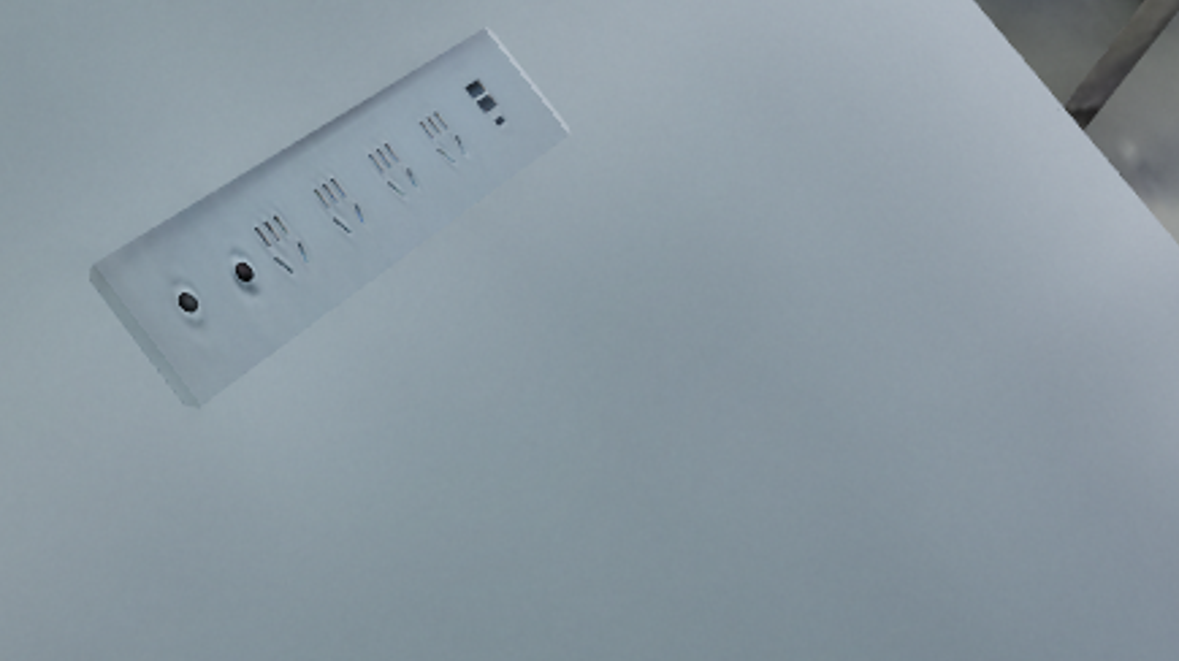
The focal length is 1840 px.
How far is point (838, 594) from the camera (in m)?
0.862
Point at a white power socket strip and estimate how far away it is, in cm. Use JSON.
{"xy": [451, 134], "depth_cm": 87.5}
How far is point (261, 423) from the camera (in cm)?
72.2
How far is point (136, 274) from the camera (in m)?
0.723
